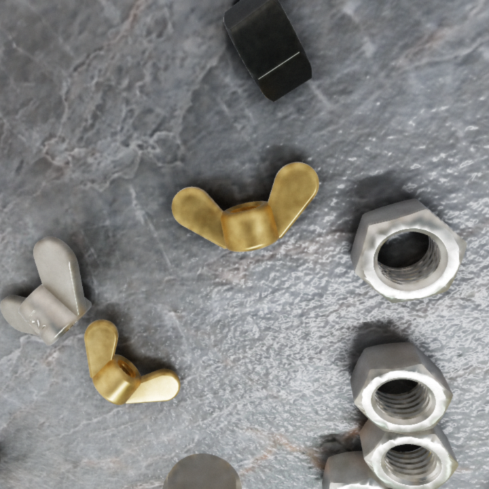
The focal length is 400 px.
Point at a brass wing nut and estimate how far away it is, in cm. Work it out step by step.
Location: (200, 212)
Edge pixels: (185, 227), (315, 196)
Apparent size = √((315 − 185)² + (227 − 196)²) = 134 px
Physical size ≈ 3.7 cm
Distance from the camera = focal length × physical size ÷ apparent size = 400 × 3.7 ÷ 134 = 11.0 cm
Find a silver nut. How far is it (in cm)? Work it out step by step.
Location: (450, 250)
Edge pixels: (362, 216), (448, 288)
Apparent size = √((448 − 362)² + (288 − 216)²) = 112 px
Physical size ≈ 2.8 cm
Distance from the camera = focal length × physical size ÷ apparent size = 400 × 2.8 ÷ 112 = 10.0 cm
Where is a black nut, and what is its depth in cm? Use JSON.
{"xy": [257, 32], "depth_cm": 8.6}
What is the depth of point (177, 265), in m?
0.134
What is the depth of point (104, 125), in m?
0.122
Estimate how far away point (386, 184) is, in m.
0.110
